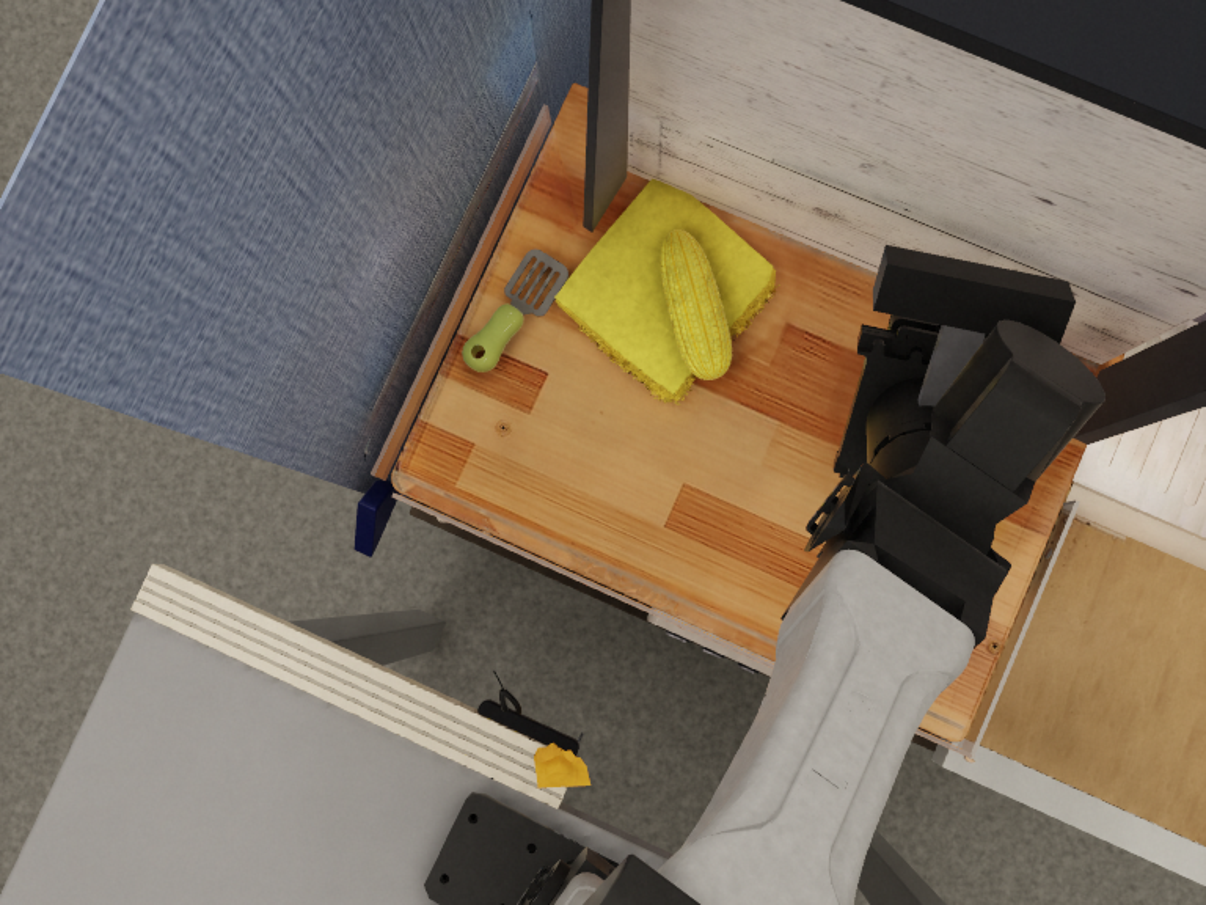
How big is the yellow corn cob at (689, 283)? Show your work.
Real size ~ 9.9 cm
Edge pixels: (676, 229), (713, 378)
Size in the image = sqrt((713 - 676)**2 + (378 - 229)**2) = 154 px
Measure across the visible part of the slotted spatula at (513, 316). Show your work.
Real size ~ 8.9 cm
Edge pixels: (477, 370), (554, 257)
Size in the image = sqrt((554 - 477)**2 + (370 - 257)**2) = 137 px
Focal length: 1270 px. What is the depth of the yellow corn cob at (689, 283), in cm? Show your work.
Distance = focal length * real size / size in the image = 1270 * 9.9 / 154 = 81.6 cm
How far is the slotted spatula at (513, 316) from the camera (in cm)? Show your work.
Distance = focal length * real size / size in the image = 1270 * 8.9 / 137 = 82.5 cm
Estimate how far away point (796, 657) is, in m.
0.486
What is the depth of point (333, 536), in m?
1.730
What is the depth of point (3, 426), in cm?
176.3
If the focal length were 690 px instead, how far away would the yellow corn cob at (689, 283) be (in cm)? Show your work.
Distance = focal length * real size / size in the image = 690 * 9.9 / 154 = 44.4 cm
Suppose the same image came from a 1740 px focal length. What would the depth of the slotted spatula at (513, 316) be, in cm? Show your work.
Distance = focal length * real size / size in the image = 1740 * 8.9 / 137 = 113.0 cm
